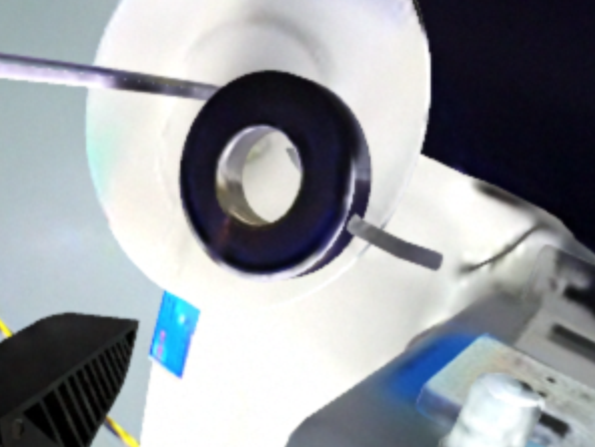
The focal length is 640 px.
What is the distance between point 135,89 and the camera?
0.781 ft

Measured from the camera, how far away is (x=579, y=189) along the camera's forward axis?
0.30 metres

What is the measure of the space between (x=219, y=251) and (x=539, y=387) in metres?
0.14

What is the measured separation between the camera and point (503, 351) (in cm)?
22.9

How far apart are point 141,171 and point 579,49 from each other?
0.22 meters

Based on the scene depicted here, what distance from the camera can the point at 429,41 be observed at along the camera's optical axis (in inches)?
12.61

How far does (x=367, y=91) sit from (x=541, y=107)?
0.10m

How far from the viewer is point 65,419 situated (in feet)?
0.43

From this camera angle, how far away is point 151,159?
0.31 metres

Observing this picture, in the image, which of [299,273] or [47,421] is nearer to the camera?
[47,421]

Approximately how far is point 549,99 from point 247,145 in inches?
5.78

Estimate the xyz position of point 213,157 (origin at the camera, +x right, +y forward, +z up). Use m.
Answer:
(-0.036, 0.272, 0.028)

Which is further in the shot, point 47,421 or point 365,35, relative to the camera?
point 365,35

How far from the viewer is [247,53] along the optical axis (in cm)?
28.4

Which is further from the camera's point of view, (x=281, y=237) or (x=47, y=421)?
(x=281, y=237)

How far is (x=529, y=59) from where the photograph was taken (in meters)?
0.29

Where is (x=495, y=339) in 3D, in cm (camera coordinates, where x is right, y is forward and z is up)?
(7.6, 23.8, -4.5)

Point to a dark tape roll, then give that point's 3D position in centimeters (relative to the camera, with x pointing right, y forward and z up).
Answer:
(327, 131), at (1.1, 24.4, 3.5)
